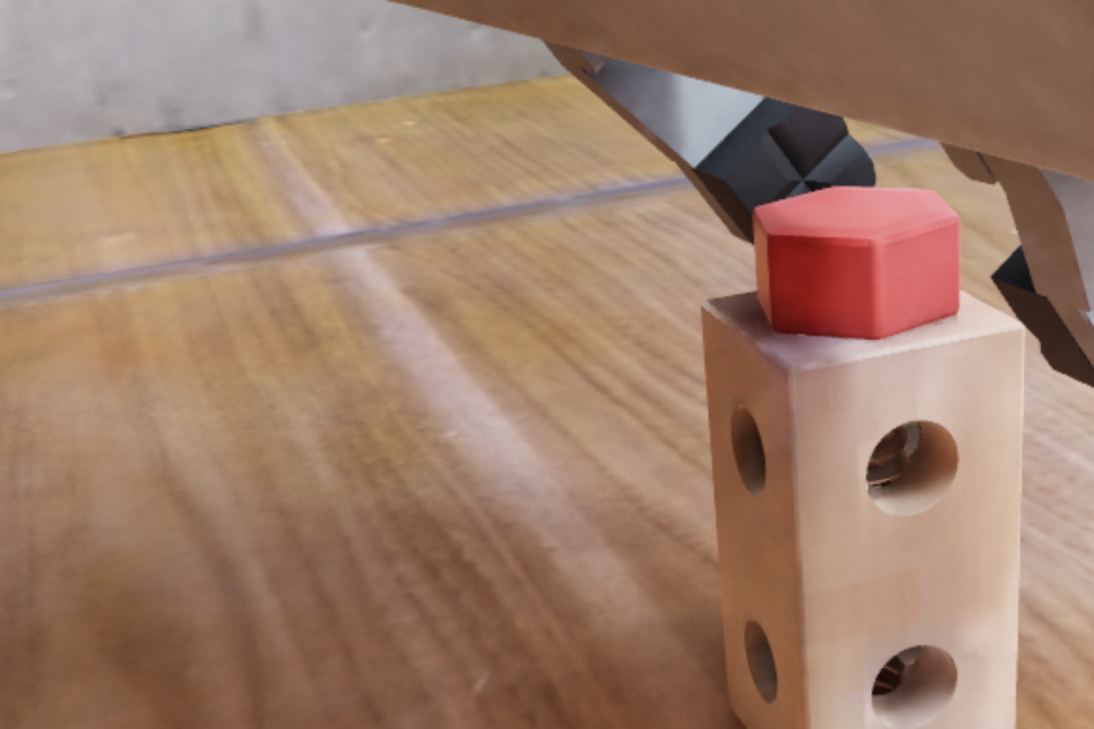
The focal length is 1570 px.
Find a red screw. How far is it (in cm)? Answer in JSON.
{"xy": [855, 234], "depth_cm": 17.6}
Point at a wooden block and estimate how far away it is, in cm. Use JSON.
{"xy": [884, 619], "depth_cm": 19.2}
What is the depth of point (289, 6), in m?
0.660
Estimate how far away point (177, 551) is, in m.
0.287
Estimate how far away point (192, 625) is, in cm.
26.1
